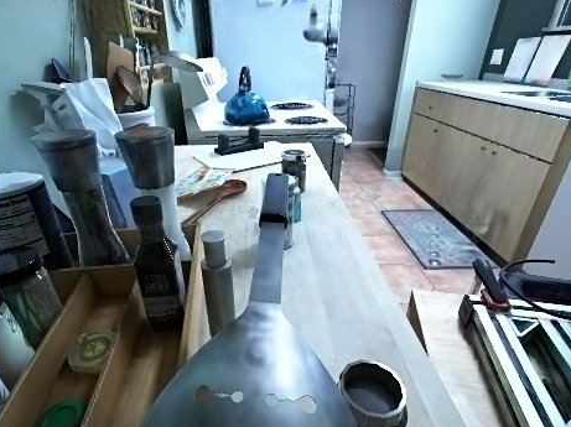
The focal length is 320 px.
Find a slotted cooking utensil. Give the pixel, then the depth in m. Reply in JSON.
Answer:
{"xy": [264, 358], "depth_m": 0.081}

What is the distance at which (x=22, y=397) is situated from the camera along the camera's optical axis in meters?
0.23

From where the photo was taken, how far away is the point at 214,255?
240 mm

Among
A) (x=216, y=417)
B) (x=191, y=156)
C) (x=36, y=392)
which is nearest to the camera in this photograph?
(x=216, y=417)

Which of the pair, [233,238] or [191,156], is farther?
[191,156]

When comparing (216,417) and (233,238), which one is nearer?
(216,417)

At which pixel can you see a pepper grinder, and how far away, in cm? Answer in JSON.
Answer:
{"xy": [88, 230], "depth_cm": 37.7}

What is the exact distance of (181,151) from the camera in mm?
1020

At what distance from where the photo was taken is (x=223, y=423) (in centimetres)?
6.5

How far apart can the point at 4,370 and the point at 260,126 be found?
3.897ft

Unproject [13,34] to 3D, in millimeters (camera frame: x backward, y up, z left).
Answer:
(-475, 269, 413)

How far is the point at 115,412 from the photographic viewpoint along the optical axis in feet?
0.83

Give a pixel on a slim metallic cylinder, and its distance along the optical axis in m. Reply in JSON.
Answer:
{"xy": [216, 277], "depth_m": 0.244}

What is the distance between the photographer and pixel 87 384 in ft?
0.90

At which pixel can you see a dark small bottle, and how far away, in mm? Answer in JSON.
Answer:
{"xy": [170, 305], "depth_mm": 320}

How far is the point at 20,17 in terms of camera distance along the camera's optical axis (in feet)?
1.62

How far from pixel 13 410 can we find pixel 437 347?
0.49m

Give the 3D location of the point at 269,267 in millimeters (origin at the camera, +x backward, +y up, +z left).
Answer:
(-128, -22, 7)

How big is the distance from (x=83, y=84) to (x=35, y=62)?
16.9 centimetres

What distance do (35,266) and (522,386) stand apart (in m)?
0.52

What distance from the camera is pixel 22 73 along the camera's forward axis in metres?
0.49
